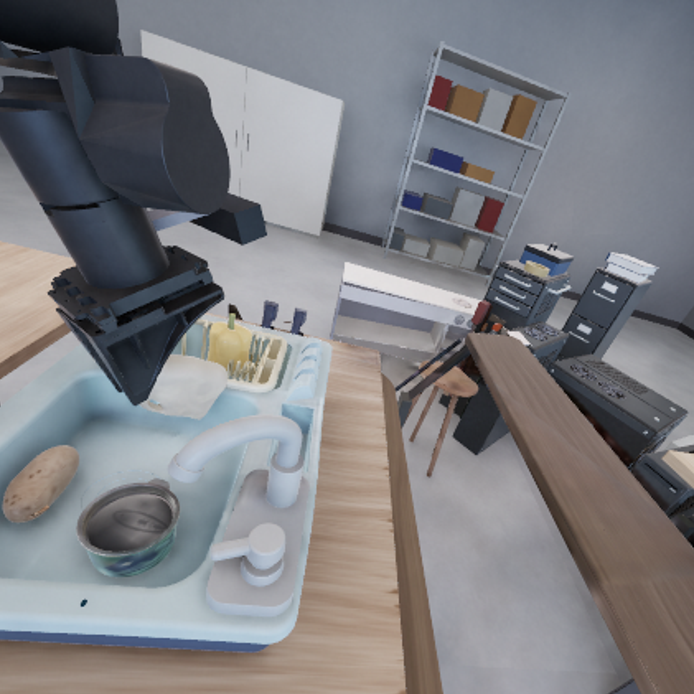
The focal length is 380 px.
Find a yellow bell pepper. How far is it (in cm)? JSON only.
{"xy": [234, 342], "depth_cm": 45.6}
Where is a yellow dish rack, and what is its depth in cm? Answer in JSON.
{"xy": [272, 353], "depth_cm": 52.2}
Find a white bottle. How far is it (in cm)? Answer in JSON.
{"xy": [182, 388], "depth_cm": 34.8}
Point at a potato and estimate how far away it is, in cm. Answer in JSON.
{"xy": [46, 467], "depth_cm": 30.4}
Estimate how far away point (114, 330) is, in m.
0.260
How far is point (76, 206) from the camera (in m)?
0.236
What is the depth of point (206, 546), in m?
0.320
